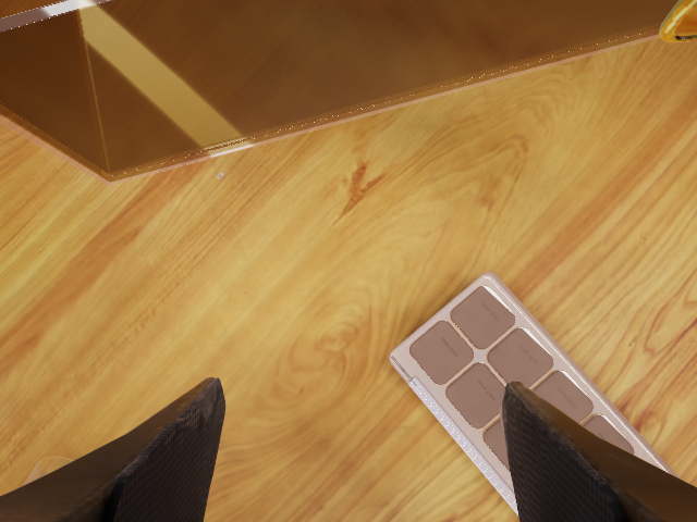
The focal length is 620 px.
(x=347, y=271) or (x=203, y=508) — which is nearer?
(x=203, y=508)

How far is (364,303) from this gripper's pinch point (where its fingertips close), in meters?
0.111

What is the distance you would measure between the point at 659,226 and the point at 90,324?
23.6cm

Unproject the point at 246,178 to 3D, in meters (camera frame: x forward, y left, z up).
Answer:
(0.266, 0.044, 0.035)

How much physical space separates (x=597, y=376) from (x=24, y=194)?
0.827ft

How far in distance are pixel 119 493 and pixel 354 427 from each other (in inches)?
6.47

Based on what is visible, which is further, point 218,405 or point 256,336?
point 256,336

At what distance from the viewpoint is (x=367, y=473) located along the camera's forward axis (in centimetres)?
24.2

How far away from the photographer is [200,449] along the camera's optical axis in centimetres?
13.0

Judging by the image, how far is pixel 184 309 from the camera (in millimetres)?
259

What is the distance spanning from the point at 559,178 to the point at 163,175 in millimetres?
167

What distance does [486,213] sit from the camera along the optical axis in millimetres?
254

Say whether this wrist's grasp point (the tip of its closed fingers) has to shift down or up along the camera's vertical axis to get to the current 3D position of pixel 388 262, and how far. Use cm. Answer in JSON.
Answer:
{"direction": "up", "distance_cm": 2.4}

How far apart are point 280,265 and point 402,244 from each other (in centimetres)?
5.1

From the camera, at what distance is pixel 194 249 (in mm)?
263

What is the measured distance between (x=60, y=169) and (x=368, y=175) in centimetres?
13.6

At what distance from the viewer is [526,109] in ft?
0.854

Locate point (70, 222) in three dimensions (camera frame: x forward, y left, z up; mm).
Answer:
(270, 121, 17)

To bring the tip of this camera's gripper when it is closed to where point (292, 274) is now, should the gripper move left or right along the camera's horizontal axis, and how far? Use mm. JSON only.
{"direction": "left", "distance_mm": 26}

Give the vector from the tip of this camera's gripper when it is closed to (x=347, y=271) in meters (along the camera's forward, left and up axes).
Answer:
(0.114, 0.003, 0.021)

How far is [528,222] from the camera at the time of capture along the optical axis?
0.252 m

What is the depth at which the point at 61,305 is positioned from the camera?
0.867ft

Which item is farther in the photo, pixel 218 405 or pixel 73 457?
pixel 73 457

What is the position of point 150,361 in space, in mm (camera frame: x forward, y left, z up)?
(257, 82, -42)

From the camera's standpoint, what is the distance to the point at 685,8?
127 millimetres
